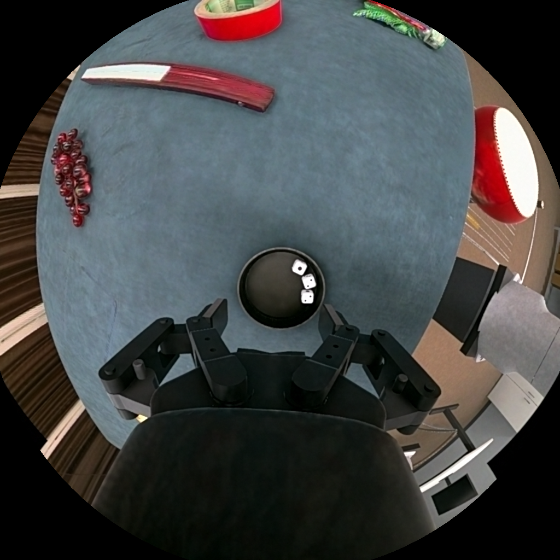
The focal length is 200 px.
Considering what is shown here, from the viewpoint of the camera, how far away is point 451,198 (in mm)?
174

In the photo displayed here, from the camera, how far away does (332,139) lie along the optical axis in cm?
16.1

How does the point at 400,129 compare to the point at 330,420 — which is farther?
the point at 400,129

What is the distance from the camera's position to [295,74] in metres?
0.136

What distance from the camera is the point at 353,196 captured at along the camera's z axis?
0.179m

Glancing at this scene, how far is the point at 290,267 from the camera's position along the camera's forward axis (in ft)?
0.645

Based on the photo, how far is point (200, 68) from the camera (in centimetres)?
12.0

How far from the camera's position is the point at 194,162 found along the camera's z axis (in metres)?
0.167

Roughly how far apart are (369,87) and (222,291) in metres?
0.286

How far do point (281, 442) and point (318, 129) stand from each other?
22.1 centimetres

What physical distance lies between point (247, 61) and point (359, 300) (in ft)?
0.997

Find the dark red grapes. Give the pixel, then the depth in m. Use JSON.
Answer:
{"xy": [85, 190], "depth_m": 0.154}

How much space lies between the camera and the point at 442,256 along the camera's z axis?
0.196 meters

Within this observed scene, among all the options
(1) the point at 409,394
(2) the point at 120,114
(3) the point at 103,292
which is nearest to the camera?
(1) the point at 409,394

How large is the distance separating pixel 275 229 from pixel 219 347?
0.451 feet

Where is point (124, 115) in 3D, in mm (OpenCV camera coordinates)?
(-194, -205, 139)

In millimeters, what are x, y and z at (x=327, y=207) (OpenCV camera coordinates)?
(46, -70, 183)

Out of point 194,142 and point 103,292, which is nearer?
point 194,142
